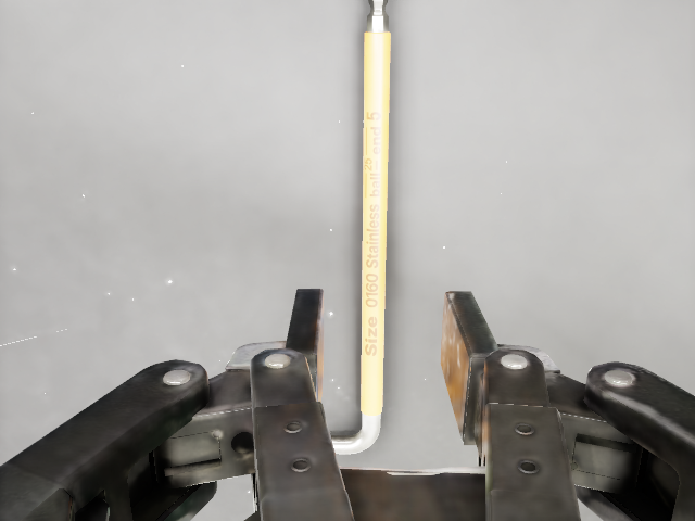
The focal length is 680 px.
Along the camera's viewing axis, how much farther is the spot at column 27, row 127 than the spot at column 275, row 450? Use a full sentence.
The spot at column 27, row 127 sits deeper in the scene than the spot at column 275, row 450, by 117 mm.
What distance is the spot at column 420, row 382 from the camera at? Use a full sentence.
The estimated depth of the spot at column 420, row 382 from the camera is 246 mm.
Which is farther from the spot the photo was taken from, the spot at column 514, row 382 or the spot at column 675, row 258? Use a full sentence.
From the camera's viewpoint, the farther of the spot at column 514, row 382 and the spot at column 675, row 258 is the spot at column 675, row 258.
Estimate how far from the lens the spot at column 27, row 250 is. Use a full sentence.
The photo places the spot at column 27, row 250 at a depth of 229 mm.
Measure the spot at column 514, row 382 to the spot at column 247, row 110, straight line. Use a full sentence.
The segment joining the spot at column 514, row 382 and the spot at column 247, row 110 has a length of 128 mm.
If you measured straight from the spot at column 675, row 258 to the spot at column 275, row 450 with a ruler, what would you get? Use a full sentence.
A straight line from the spot at column 675, row 258 to the spot at column 275, row 450 would be 182 mm long.
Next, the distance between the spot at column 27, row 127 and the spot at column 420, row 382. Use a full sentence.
Taking depth into account, the spot at column 27, row 127 and the spot at column 420, row 382 are 157 mm apart.
